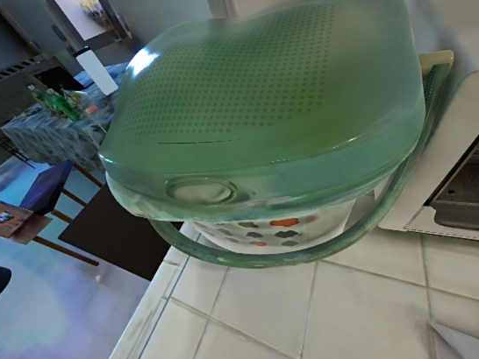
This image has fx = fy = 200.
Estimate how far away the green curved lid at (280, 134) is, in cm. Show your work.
Actual size ≈ 21.2 cm
Edges: (106, 134), (427, 134)
Apparent size = 427 - 106 = 321 px
Distance = focal length * actual size / apparent size = 200 * 21.2 / 321 = 13.2 cm
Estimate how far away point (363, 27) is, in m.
0.121
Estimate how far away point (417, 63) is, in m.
0.104
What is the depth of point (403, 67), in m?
0.102
